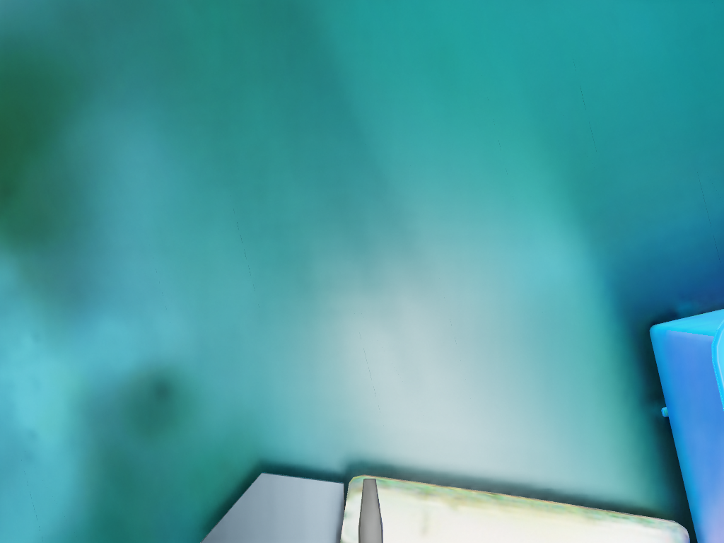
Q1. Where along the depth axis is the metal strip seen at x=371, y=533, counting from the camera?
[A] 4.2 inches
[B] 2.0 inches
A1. A

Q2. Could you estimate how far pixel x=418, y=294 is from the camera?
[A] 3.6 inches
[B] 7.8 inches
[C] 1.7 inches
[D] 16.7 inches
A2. B

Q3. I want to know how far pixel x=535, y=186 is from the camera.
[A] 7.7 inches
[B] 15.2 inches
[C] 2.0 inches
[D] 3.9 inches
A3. A

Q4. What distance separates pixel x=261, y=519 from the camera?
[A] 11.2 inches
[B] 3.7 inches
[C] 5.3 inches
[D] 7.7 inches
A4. D

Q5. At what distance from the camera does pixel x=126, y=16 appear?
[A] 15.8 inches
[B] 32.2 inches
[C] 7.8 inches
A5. C

